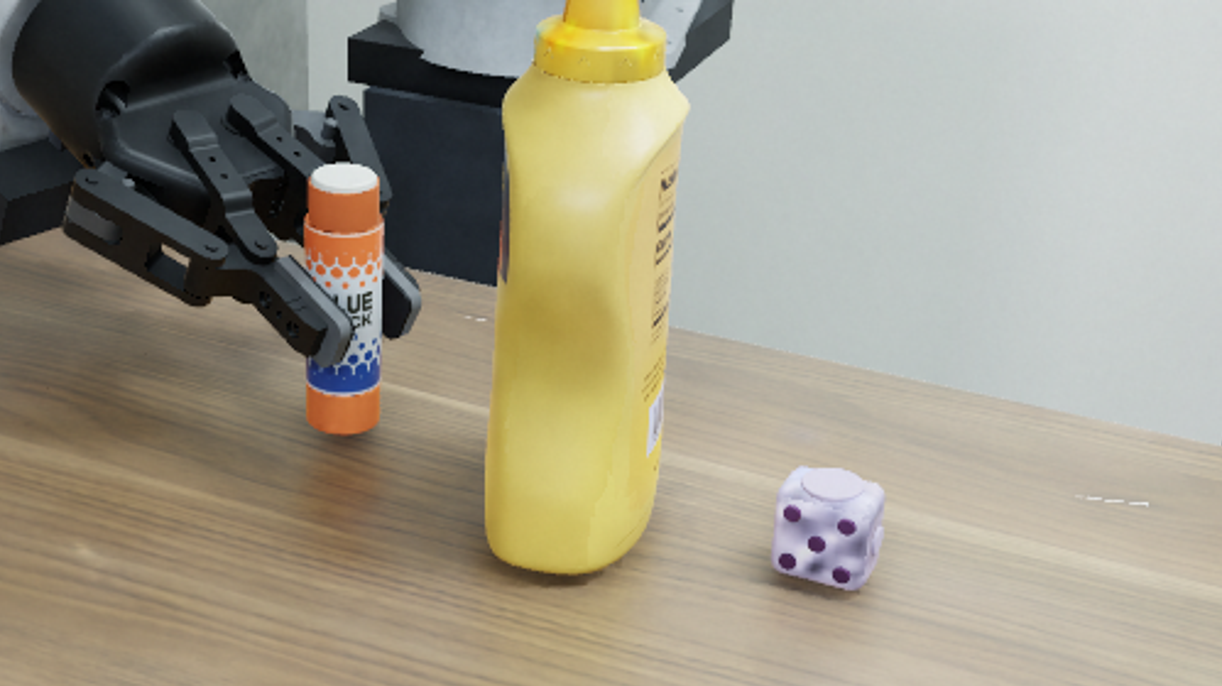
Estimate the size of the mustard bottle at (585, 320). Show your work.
Actual size ≈ 15.7 cm
Edge pixels: (573, 572), (597, 83)
Apparent size = √((597 - 573)² + (572 - 83)²) = 490 px
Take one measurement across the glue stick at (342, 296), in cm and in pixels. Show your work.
Actual size ≈ 9.8 cm
Edge pixels: (342, 164), (342, 433)
Apparent size = 433 - 164 = 269 px
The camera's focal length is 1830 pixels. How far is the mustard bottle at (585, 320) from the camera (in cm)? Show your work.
Depth = focal length · actual size / apparent size = 1830 · 15.7 / 490 = 58.6 cm
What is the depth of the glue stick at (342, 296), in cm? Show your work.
Depth = focal length · actual size / apparent size = 1830 · 9.8 / 269 = 66.7 cm
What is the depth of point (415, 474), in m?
0.66
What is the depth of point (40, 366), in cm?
72.7
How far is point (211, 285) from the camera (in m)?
0.64
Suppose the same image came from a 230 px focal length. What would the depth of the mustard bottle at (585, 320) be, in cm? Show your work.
Depth = focal length · actual size / apparent size = 230 · 15.7 / 490 = 7.4 cm
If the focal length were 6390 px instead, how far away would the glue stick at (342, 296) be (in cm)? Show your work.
Depth = focal length · actual size / apparent size = 6390 · 9.8 / 269 = 232.8 cm
